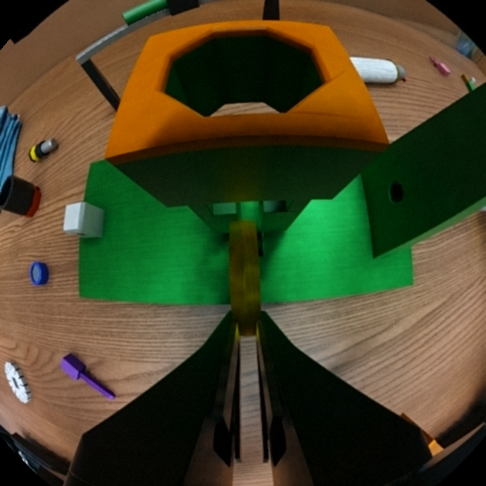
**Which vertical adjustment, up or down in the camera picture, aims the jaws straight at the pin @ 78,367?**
down

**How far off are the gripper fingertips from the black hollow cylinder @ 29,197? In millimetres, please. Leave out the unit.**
257

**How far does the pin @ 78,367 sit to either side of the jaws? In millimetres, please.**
left: 151

